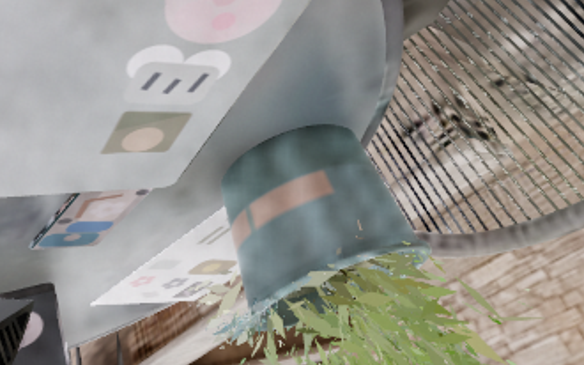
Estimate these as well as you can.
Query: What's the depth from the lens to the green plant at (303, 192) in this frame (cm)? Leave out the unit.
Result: 42.1
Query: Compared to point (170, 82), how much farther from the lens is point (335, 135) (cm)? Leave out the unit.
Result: 14.8
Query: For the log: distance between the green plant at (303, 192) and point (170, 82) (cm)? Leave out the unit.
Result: 14.8
